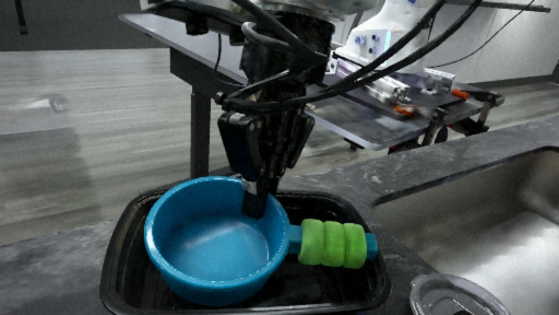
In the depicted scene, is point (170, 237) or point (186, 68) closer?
point (170, 237)

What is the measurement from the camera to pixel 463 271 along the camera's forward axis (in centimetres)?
60.8

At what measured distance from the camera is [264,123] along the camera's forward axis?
30.9cm

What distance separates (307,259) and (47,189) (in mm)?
1904

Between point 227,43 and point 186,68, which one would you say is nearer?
point 227,43

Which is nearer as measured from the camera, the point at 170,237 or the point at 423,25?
the point at 423,25

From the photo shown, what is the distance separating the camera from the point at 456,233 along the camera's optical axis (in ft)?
2.252

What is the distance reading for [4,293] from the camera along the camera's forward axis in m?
0.310

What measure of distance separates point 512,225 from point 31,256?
0.788 meters

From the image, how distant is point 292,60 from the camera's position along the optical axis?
0.291 meters

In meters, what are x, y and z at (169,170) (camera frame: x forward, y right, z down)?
(2.112, -0.612, 0.070)

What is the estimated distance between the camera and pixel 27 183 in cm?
185.8

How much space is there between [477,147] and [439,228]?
6.47 inches

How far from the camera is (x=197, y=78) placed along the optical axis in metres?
1.276

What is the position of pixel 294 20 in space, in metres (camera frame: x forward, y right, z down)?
(0.285, 0.011, -0.103)

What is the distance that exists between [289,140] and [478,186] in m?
0.491

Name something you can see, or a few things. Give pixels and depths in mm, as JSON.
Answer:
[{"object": "plastic pan", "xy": [187, 231], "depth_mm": 354}]

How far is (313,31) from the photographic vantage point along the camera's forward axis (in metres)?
0.293
